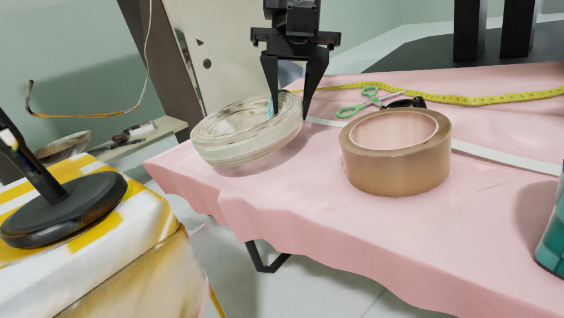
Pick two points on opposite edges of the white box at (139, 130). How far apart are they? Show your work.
True size ~ 8.7 cm
Edges: (130, 134), (155, 125)
Size in the image = sqrt((155 - 130)**2 + (134 - 125)**2) = 27 px
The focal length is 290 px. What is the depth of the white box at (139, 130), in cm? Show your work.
Distance from the camera = focal length * true size / size in the image = 290 * 8.7 / 27 = 93.4 cm
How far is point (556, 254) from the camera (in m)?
0.16
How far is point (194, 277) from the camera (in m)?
0.32
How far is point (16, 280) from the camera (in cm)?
22.9
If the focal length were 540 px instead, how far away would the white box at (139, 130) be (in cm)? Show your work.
Distance from the camera = focal length * true size / size in the image = 540 * 8.7 / 27 = 174.0 cm
